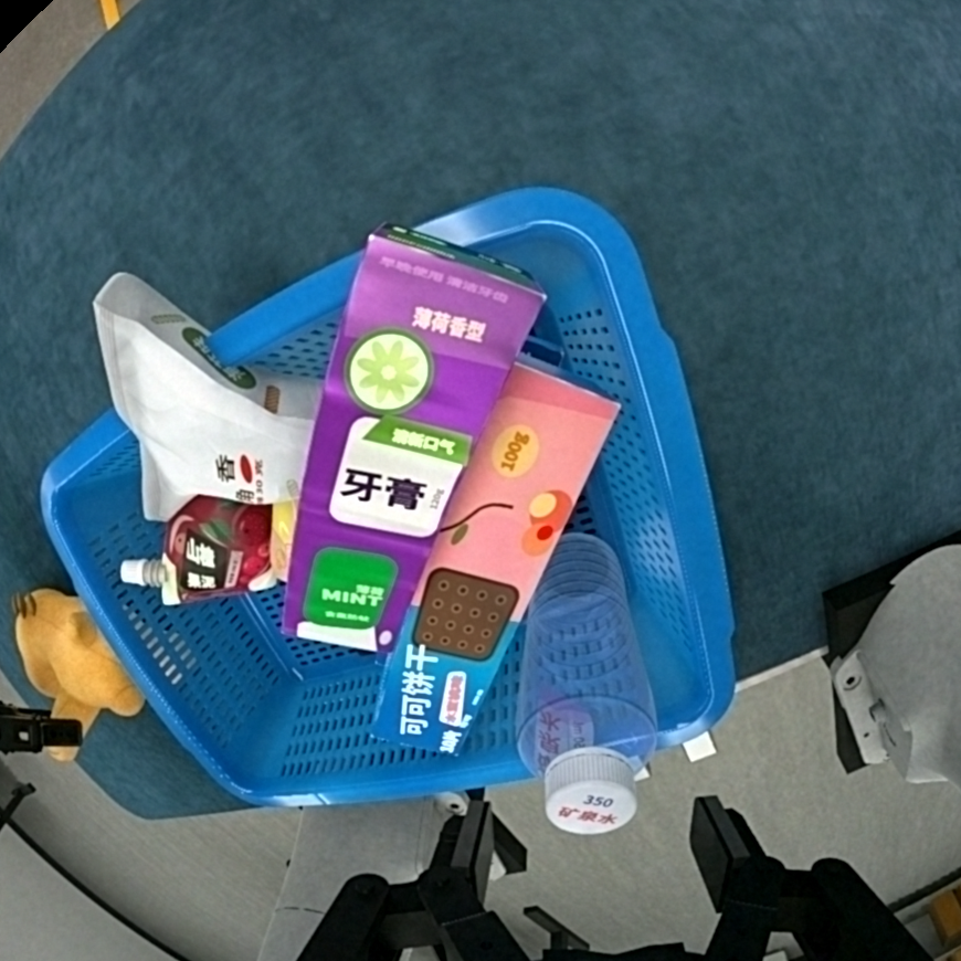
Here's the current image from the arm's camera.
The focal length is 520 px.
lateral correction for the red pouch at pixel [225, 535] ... left 182 millimeters
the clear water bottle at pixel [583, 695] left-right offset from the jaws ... left 2 millimeters
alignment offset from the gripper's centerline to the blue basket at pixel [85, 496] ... left 292 millimeters and up 118 millimeters
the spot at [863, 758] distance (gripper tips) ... 369 millimeters
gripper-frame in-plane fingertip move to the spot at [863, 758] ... right 269 millimeters and down 119 millimeters
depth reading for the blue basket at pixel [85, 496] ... 217 millimeters
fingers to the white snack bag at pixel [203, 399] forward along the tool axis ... 22 millimeters
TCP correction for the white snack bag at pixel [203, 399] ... left 149 millimeters and up 148 millimeters
